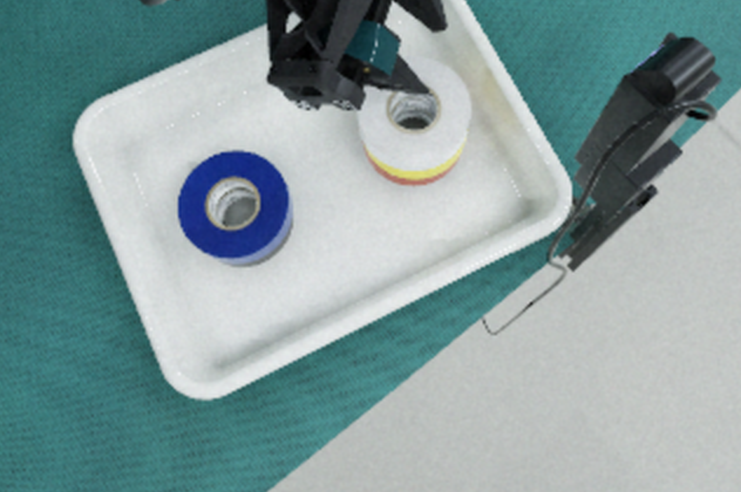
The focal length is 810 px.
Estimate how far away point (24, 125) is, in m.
0.61
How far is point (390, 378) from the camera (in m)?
0.55
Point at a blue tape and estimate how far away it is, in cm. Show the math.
Position in the image: (233, 165)
Opposite edges: (183, 233), (285, 182)
Size in the image = √((285 - 183)² + (233 - 182)²) = 114 px
Actual size ≈ 7.6 cm
Distance = focal length × actual size / size in the image = 810 × 7.6 / 114 = 54.0 cm
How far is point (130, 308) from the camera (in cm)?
56.9
